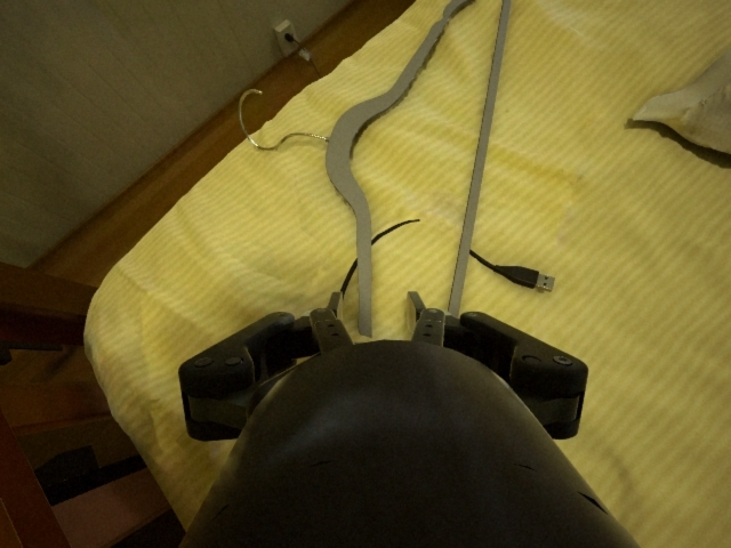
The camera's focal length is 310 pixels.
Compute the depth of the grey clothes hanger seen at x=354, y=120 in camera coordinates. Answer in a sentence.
The z-distance from the camera to the grey clothes hanger seen at x=354, y=120 is 28.4 centimetres.
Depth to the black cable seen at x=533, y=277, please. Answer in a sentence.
Relative to the camera, the black cable seen at x=533, y=277 sits at a depth of 24.0 centimetres.
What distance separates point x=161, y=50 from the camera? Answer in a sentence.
In camera coordinates, point x=161, y=50 has a depth of 107.8 centimetres.
